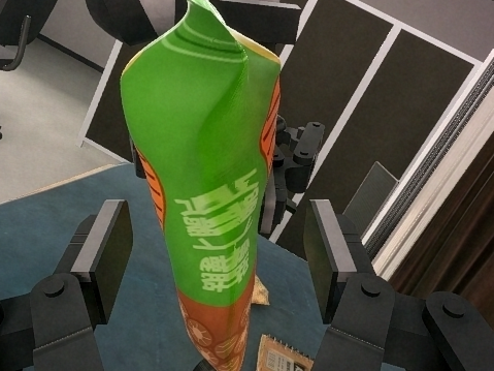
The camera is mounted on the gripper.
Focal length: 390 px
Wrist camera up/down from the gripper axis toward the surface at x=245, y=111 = up
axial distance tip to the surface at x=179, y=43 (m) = 0.008
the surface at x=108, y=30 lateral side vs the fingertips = left
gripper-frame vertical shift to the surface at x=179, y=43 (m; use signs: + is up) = +0.062
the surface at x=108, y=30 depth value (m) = 0.376
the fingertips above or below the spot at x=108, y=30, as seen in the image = below
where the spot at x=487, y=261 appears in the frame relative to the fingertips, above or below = below
